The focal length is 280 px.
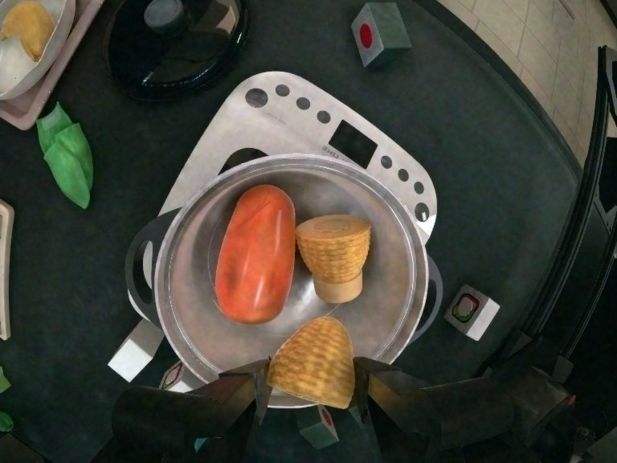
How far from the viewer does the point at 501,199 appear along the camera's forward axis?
0.223m

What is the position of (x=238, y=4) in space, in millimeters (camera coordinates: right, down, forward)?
(-47, -153, 145)

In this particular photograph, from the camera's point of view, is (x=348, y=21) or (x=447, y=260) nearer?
(x=348, y=21)

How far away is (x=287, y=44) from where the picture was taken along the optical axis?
0.169 m

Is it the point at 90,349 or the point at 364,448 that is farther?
the point at 364,448

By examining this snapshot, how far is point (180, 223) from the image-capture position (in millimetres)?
103

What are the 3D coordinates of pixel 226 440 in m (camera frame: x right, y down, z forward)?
(-0.028, 0.071, 0.076)

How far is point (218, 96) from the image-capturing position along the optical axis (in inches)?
6.67

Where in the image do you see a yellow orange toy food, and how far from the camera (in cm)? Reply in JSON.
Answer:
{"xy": [313, 367], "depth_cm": 9.7}

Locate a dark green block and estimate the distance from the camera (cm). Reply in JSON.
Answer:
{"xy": [314, 419], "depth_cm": 19.7}

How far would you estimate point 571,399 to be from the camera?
17.8cm

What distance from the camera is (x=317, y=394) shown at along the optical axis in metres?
0.092

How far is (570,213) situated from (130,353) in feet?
1.565

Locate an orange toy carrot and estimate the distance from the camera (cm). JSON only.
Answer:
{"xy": [262, 239], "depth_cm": 12.0}

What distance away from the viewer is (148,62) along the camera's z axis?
0.469ft

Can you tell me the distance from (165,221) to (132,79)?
4.77 inches

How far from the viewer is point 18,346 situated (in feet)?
0.556

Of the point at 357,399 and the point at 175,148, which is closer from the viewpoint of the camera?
the point at 357,399

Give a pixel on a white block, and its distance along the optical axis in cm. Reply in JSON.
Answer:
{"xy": [478, 310], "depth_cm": 20.0}

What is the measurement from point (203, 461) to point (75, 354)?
0.221m

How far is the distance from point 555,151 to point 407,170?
0.227 meters
